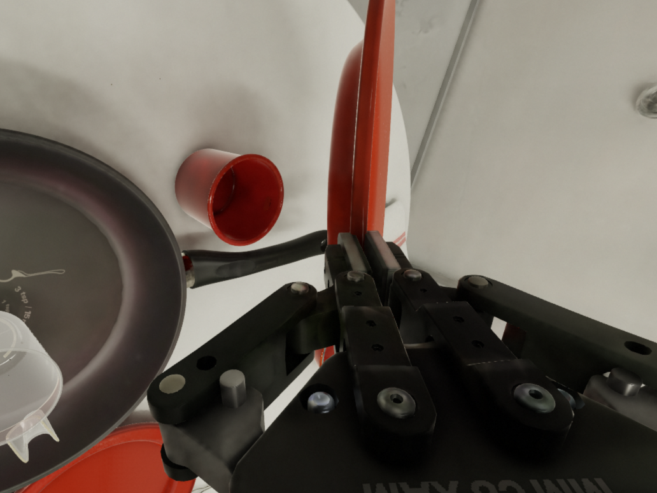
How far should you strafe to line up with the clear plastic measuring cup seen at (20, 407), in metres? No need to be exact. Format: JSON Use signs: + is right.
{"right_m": -0.25}
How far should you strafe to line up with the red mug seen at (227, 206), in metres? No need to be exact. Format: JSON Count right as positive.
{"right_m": -0.09}
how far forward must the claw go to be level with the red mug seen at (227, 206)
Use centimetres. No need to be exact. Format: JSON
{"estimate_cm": 29}
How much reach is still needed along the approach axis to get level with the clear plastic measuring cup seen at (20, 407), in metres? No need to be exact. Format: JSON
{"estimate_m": 0.08}
